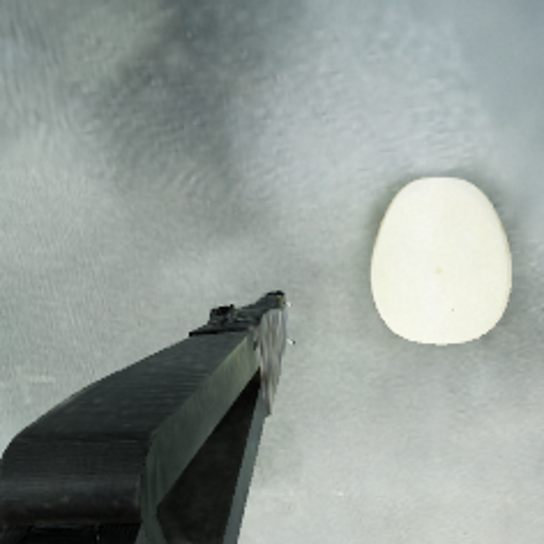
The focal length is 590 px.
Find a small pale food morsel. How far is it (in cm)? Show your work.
Pixel: (429, 250)
Opposite edges: (371, 260), (511, 260)
Apparent size = 511 - 371 = 140 px
Physical size ≈ 3.6 cm
Depth = focal length × physical size / apparent size = 590 × 3.6 / 140 = 15.2 cm
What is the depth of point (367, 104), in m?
0.152
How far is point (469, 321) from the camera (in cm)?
16.4
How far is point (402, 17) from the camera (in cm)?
14.4
